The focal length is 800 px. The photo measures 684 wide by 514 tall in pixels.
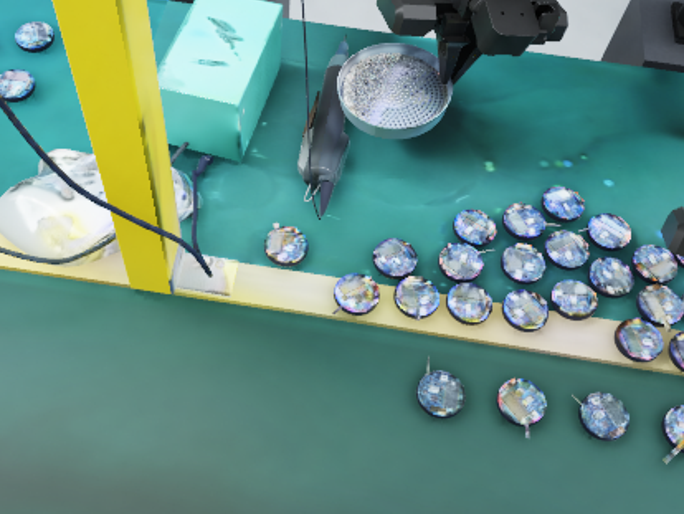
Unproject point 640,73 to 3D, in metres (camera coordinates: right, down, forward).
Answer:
(0.366, -0.226, 0.998)

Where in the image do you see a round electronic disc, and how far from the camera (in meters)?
[519, 409], 0.750 meters

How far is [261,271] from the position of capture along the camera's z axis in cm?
80.8

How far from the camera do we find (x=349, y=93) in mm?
842

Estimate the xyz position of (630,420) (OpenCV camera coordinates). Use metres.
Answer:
(0.270, 0.153, 0.768)

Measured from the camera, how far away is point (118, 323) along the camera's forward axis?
0.773 m

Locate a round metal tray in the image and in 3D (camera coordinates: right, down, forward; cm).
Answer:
(417, 81), at (8.0, -18.7, 85.3)

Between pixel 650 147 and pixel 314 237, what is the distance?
410 mm

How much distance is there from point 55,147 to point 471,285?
0.475m

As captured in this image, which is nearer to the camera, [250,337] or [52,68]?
[250,337]

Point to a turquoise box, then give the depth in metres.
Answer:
[237, 43], 0.833 metres

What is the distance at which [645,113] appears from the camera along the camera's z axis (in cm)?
96.5

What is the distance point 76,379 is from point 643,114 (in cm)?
70.5

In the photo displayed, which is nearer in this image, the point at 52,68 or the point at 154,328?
the point at 154,328

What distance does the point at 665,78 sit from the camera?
0.997 metres

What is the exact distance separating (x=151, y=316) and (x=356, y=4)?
59.28 inches

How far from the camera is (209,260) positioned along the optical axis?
31.76 inches

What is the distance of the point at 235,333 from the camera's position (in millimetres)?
778

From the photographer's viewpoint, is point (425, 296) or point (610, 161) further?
point (610, 161)

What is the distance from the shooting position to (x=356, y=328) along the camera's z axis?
2.600ft

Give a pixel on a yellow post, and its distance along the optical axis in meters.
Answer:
[119, 128], 0.579 meters
